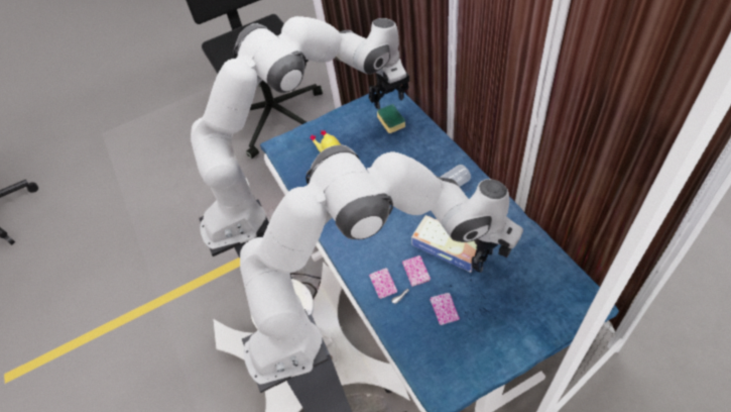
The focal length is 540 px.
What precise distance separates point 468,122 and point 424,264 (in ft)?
2.63

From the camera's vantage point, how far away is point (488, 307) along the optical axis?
154.1 centimetres

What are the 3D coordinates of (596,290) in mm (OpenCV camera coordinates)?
(652, 239, 1540)

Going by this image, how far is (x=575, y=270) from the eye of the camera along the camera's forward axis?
1.58m

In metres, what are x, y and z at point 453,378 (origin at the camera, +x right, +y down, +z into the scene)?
(0.231, 0.455, 1.427)

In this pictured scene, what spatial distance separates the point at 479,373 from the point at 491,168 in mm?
917

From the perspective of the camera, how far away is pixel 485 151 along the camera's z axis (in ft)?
6.89

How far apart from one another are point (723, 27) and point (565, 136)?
55.8 cm

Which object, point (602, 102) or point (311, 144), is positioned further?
point (311, 144)

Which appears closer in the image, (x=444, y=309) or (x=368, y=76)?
(x=444, y=309)

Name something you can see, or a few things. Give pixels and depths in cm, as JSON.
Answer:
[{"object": "office chair", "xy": [220, 50], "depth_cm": 280.2}]

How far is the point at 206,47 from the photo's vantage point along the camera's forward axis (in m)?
2.84

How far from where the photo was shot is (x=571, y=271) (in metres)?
1.58

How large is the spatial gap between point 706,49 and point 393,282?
971mm

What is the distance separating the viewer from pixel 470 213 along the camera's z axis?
1330 millimetres

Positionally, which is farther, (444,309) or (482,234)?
(444,309)

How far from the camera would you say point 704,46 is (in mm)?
1220

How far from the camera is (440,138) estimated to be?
196.4cm
